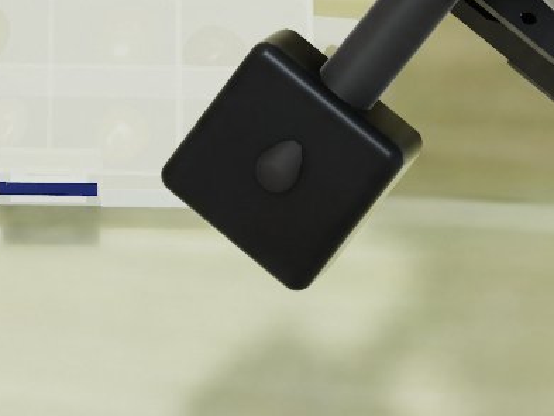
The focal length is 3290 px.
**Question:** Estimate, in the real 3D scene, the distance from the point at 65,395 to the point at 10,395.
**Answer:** 1.4 cm

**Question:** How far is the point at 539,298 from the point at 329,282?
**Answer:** 5.5 cm

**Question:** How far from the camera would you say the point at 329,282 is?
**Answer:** 86.2 cm

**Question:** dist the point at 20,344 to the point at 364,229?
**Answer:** 9.6 cm

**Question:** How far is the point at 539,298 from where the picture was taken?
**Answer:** 86.5 cm

